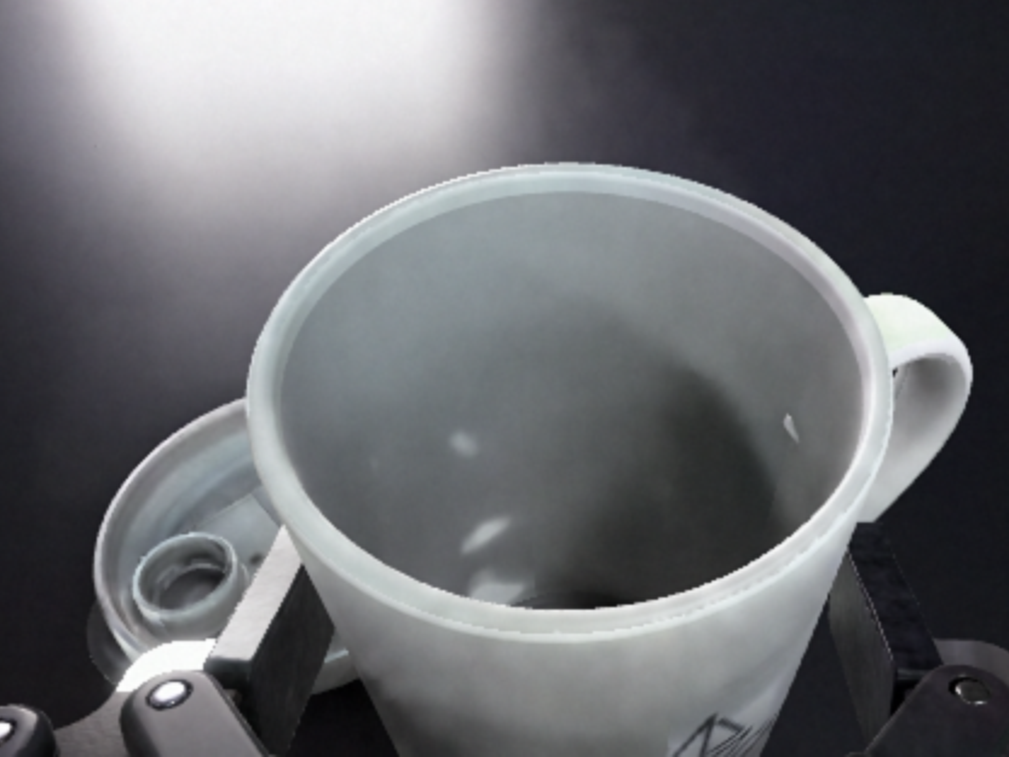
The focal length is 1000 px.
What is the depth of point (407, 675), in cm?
12.1
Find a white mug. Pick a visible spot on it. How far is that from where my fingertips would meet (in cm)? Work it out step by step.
Where the fingertips would meet: at (586, 530), depth: about 18.3 cm
White mug: at (540, 559), depth: about 22.8 cm
Forward = object depth - fingertip depth = 22.8 - 18.3 = 4.5 cm
Right of the fingertips: about -1.2 cm
Down from the fingertips: about 1.6 cm
Straight-line distance = sqrt(forward^2 + right^2 + down^2) = sqrt(4.5^2 + (-1.2)^2 + 1.6^2) = 4.9 cm
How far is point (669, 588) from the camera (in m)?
0.225
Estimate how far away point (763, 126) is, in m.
0.399
